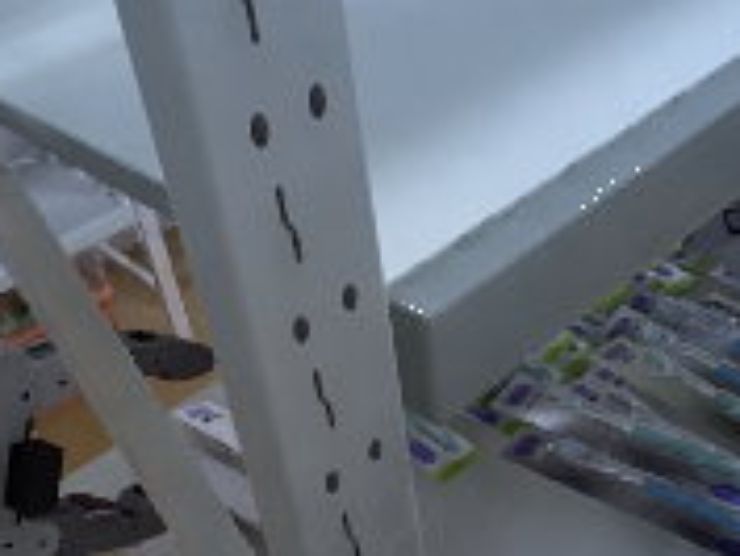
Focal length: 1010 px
Question: Judging by depth only, is the spot at (298, 127) nearer to the viewer than the spot at (537, 81)?
Answer: yes

Question: What's the camera depth reading for the spot at (119, 466) in centimetres?
Answer: ~86.7 centimetres

Question: Is the spot at (6, 470) or is the spot at (436, 457) the farther one from the camera?
Answer: the spot at (436, 457)

